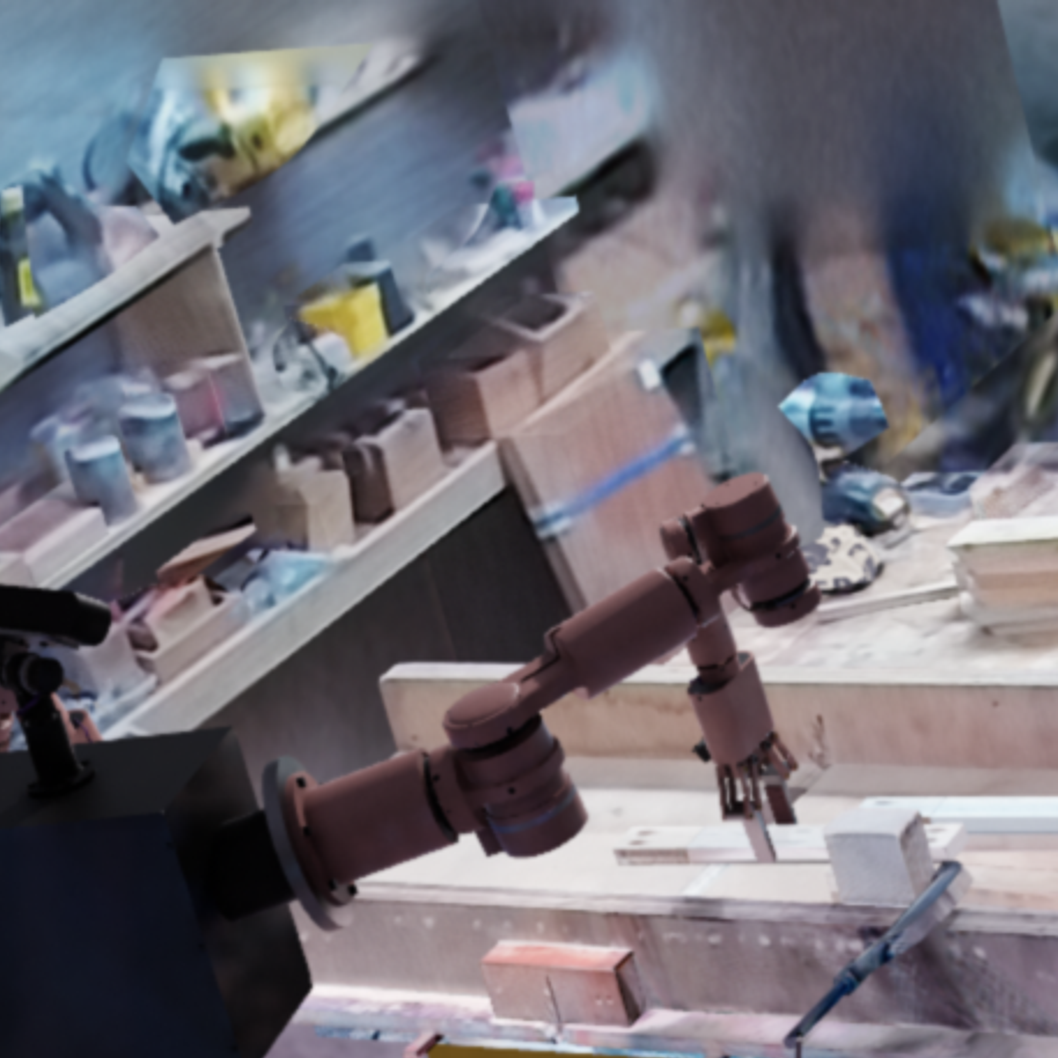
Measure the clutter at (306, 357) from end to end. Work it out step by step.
Actual size ~ 10.6 cm
Edges: (282, 333), (335, 386)
Apparent size = sqrt((335 - 282)**2 + (386 - 333)**2) = 75 px
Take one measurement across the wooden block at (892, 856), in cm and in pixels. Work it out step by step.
Actual size ~ 9.8 cm
Edges: (828, 856), (932, 856)
Apparent size = 932 - 828 = 104 px
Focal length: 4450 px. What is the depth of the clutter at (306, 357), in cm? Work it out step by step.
Distance = focal length * actual size / apparent size = 4450 * 10.6 / 75 = 628.9 cm
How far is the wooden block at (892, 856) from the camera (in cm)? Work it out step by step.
Distance = focal length * actual size / apparent size = 4450 * 9.8 / 104 = 419.3 cm
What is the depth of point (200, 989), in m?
4.082
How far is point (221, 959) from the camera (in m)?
4.083
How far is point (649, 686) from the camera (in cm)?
490.8
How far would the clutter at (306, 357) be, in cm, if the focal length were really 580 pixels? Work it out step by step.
Distance = focal length * actual size / apparent size = 580 * 10.6 / 75 = 82.0 cm
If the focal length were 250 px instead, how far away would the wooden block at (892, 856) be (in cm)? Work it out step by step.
Distance = focal length * actual size / apparent size = 250 * 9.8 / 104 = 23.6 cm
